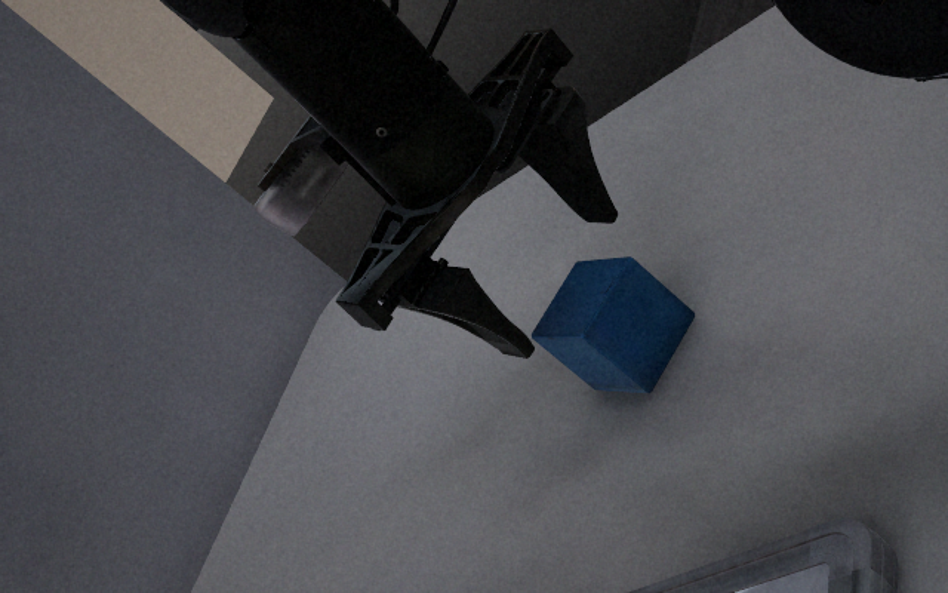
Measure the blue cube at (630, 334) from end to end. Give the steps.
Real size ~ 6.9 cm
Opposite edges: (558, 289), (670, 359)
Size in pixels = sqrt((670 - 558)**2 + (359 - 289)**2) = 132 px
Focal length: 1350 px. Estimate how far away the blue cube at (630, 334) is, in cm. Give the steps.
Distance = focal length * real size / size in pixels = 1350 * 6.9 / 132 = 70.6 cm
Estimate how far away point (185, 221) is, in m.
1.096
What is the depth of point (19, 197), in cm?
100.1
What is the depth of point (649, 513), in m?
0.604
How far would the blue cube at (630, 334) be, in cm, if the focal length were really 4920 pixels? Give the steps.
Distance = focal length * real size / size in pixels = 4920 * 6.9 / 132 = 257.2 cm
